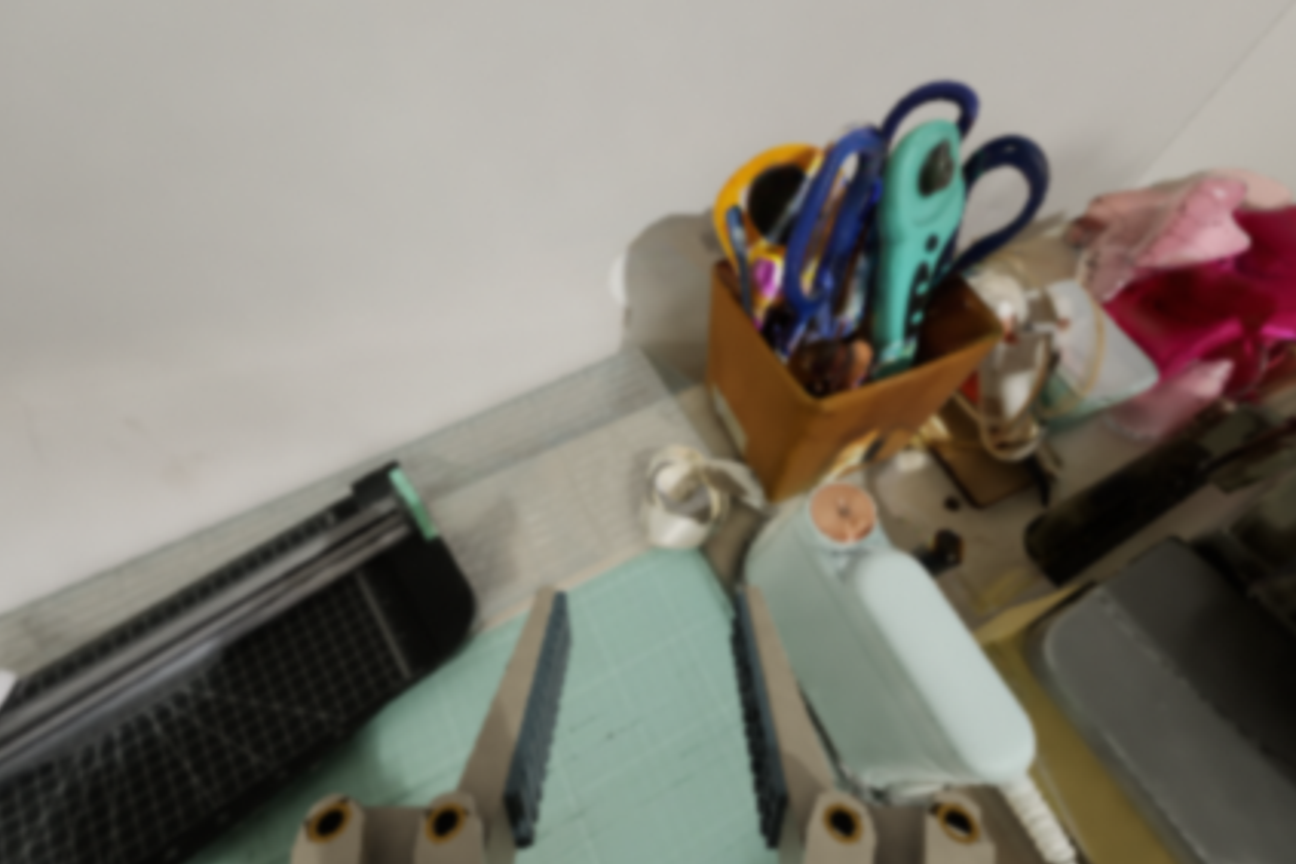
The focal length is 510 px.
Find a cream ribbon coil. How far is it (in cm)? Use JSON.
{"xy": [666, 534], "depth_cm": 35.1}
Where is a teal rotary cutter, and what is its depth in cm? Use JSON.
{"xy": [914, 194], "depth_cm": 26.4}
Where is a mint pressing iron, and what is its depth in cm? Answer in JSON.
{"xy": [902, 733], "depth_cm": 24.2}
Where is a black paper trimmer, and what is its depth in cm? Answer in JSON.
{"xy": [344, 592], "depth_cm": 33.3}
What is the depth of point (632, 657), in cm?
32.7
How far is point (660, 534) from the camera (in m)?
0.35
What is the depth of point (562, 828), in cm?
28.7
